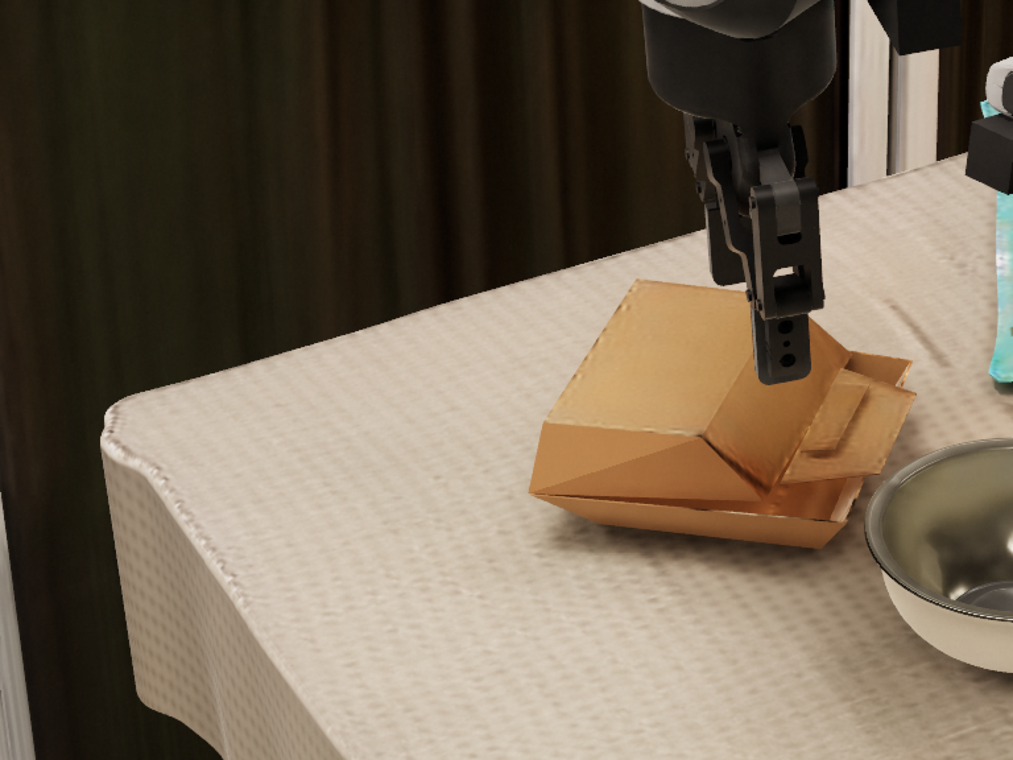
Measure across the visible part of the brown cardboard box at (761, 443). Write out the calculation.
True size ≈ 13.9 cm
Edges: (577, 368), (862, 485)
Size in pixels = √((862 − 577)² + (485 − 368)²) = 308 px
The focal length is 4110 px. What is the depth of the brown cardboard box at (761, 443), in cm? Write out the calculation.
Distance from the camera = focal length × true size ÷ size in pixels = 4110 × 13.9 ÷ 308 = 185.5 cm
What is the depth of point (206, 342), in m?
2.227
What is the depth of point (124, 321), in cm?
219.4
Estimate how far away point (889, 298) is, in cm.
202.9
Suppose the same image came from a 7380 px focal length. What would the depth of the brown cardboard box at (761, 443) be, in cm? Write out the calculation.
Distance from the camera = focal length × true size ÷ size in pixels = 7380 × 13.9 ÷ 308 = 333.1 cm
